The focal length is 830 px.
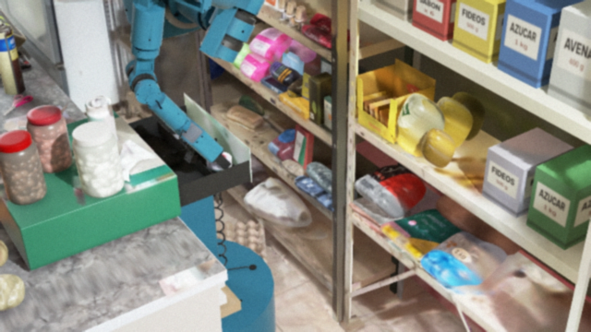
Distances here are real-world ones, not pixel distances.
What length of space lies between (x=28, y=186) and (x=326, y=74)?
1.246 meters

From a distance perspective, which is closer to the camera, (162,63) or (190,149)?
(190,149)

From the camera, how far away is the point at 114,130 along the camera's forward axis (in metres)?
2.007

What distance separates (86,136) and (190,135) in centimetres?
25.2

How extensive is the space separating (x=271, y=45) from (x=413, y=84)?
0.667m

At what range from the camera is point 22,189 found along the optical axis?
1.786 metres

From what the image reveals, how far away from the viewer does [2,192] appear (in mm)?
1853

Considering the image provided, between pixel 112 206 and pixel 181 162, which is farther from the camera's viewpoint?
pixel 181 162

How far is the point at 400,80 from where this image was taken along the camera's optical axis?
265.9 cm

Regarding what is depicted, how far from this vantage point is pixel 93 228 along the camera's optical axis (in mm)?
1841

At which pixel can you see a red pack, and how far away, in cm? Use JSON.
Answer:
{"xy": [307, 30], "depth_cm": 264.4}

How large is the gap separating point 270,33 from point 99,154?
1448 millimetres

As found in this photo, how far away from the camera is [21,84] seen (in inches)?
98.24

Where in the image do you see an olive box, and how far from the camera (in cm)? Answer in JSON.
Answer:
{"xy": [317, 91], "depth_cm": 273.8}

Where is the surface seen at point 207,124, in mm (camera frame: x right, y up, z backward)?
(-233, 111, -2177)

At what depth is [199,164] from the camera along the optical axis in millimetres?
2073

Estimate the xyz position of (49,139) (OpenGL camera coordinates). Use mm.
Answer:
(-555, 59, -1862)

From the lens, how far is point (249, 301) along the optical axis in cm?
289.0

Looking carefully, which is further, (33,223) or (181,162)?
(181,162)
